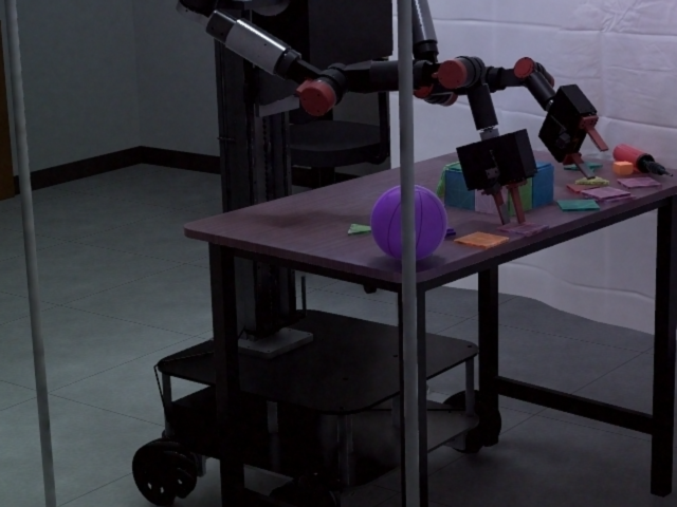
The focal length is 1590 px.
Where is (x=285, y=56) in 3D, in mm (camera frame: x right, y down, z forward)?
(-104, -384, 3101)

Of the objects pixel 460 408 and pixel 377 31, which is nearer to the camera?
pixel 377 31

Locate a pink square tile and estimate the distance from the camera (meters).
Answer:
(526, 226), 3.018 meters

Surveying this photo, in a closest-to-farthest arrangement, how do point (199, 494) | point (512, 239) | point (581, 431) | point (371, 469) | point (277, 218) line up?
point (512, 239) → point (277, 218) → point (371, 469) → point (199, 494) → point (581, 431)

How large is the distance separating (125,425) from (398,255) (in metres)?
1.569

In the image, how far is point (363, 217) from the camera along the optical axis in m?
3.155

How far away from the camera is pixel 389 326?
387.0cm

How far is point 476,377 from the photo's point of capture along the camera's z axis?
4417 millimetres

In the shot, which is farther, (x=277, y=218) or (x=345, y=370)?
(x=345, y=370)

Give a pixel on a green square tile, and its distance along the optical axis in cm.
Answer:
(588,206), 315.9 cm

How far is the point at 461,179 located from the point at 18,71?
36.16 inches

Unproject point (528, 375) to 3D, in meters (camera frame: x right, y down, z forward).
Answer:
(0.527, 0.339, 4.422)

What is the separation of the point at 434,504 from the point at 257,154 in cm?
89.2

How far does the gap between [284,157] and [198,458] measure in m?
0.720

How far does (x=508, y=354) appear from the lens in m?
4.602

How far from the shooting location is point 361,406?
334.9cm

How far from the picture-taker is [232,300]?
3.174 m

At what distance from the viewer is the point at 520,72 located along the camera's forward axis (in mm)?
3431

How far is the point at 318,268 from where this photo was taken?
296.5cm

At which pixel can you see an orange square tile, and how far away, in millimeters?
[476, 237], 2952 millimeters
